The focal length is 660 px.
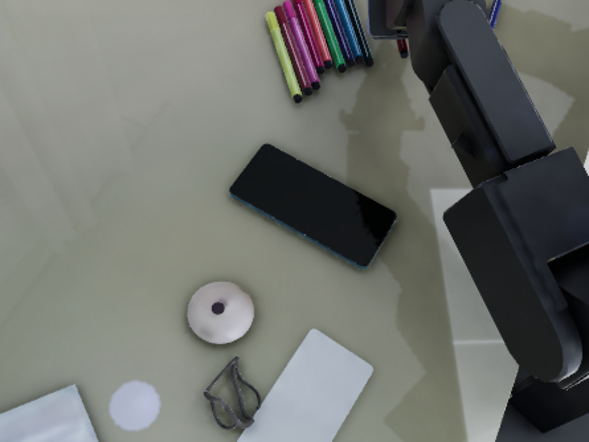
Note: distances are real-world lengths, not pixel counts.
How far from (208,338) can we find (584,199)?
0.343 meters

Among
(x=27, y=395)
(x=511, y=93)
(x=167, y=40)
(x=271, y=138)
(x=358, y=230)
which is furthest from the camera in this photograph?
(x=167, y=40)

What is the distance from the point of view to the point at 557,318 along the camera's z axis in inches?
18.97

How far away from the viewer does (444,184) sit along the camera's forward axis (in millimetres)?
704

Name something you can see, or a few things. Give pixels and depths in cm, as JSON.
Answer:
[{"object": "purple marker", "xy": [346, 53], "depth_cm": 76.9}, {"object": "black smartphone", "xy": [265, 185], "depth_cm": 67.9}, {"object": "light grey rectangular plate", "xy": [298, 428], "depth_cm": 57.0}, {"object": "dark magenta marker", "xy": [314, 54], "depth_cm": 76.4}, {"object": "dark grey accessory", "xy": [234, 365], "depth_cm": 58.1}]

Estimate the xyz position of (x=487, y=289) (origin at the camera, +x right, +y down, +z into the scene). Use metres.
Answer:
(0.164, 0.058, 0.546)

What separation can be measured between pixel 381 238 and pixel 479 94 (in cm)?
18.4

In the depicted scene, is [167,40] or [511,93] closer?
[511,93]

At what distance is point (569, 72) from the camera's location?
2.602 feet

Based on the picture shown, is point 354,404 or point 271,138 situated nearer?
point 354,404

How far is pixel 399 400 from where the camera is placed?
590 millimetres

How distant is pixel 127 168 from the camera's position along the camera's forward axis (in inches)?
27.08

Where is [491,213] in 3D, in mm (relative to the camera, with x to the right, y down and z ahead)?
(154, -6, 507)

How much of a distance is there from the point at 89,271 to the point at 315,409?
250mm

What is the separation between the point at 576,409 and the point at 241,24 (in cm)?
72.1

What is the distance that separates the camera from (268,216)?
666mm

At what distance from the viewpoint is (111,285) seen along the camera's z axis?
0.626 metres

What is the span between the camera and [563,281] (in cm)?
49.6
